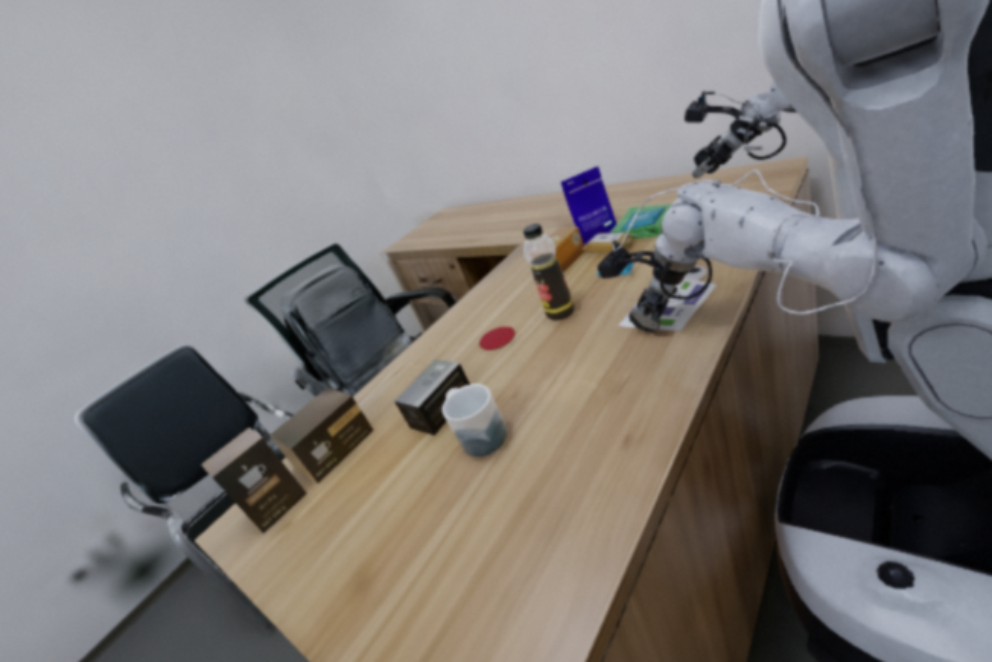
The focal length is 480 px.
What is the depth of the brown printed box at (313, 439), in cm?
92.3
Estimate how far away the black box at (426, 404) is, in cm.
94.8
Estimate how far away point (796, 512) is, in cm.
107.1
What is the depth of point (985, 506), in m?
0.886
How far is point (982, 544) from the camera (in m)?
0.821
